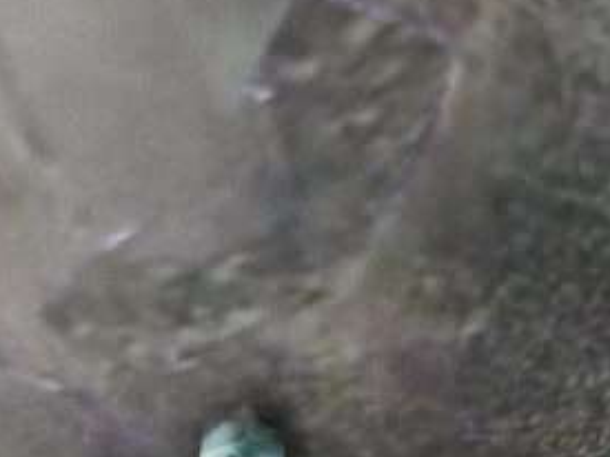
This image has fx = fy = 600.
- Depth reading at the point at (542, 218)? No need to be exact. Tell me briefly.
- Depth: 4 in.
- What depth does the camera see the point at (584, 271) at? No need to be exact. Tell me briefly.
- 4 in, roughly.
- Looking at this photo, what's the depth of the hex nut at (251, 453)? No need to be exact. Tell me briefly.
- Maybe 4 in.
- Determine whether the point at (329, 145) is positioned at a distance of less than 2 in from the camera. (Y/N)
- N
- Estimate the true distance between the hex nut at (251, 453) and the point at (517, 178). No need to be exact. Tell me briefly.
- Around 3 in, point to point.
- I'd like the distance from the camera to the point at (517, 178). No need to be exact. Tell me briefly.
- 4 in or so.
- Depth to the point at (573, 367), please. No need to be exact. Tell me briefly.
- About 5 in.
